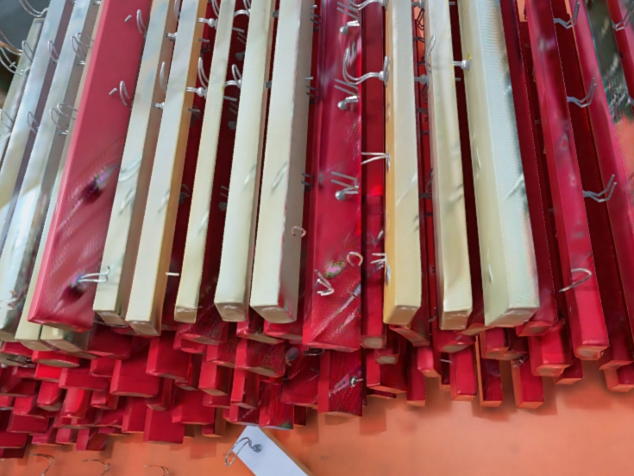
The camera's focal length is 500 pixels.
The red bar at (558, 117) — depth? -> Depth: 0.341 meters.
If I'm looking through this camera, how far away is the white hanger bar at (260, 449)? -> The camera is 0.493 meters from the white hanger bar at (260, 449).
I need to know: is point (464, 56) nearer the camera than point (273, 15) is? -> Yep.
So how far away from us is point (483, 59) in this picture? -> It's 0.333 meters away.
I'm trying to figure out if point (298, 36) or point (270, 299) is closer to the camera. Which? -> Point (270, 299) is nearer.
